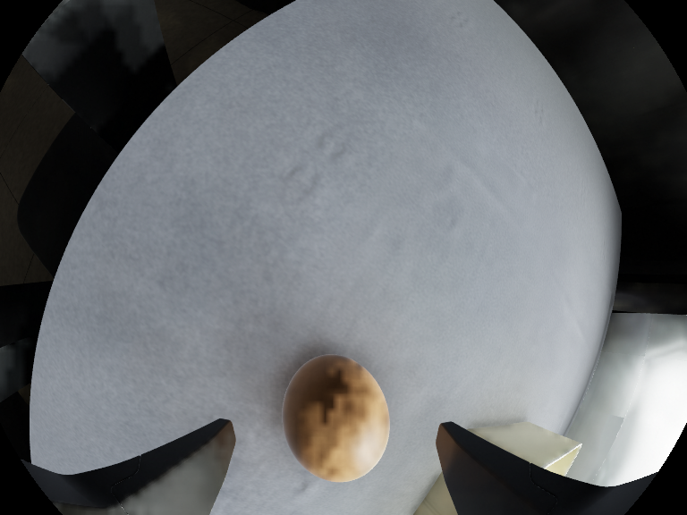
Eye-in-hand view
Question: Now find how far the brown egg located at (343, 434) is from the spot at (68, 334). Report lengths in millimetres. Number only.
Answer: 132

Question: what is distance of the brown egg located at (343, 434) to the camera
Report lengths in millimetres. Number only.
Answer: 73

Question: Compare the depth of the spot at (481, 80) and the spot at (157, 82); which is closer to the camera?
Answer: spot at (481, 80)

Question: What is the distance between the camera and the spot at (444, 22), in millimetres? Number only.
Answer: 155

